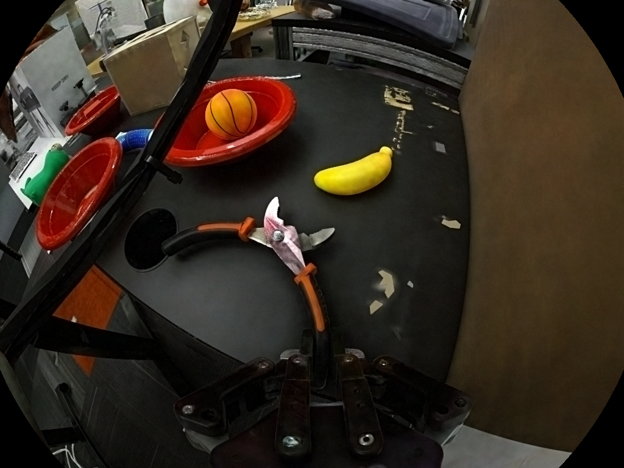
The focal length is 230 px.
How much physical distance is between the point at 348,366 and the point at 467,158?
11.98 inches

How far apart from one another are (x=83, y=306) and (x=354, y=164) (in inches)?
59.95

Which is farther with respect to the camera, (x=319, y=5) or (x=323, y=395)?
(x=319, y=5)

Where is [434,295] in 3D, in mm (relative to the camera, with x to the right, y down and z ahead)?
(108, 54, 182)

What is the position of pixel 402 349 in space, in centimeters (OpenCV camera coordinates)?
(7.2, 9.2, 16.2)

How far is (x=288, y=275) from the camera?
0.627 ft

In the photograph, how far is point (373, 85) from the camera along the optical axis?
344 mm

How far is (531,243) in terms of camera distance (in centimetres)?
10.7

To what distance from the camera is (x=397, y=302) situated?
0.180 m

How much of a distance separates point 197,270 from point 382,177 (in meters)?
0.195

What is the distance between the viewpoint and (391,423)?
67 millimetres

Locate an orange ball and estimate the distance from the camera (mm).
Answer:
[226,121], 222 mm

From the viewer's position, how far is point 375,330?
0.170m

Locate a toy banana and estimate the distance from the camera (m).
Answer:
(353, 174), 0.204 m

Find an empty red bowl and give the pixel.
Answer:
(63, 191)

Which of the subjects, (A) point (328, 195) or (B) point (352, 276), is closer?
(B) point (352, 276)

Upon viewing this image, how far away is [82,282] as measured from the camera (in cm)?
88.0

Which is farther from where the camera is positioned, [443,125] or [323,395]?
[443,125]

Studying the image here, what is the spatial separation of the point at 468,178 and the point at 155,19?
1.065 metres

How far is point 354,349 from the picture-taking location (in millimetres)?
130
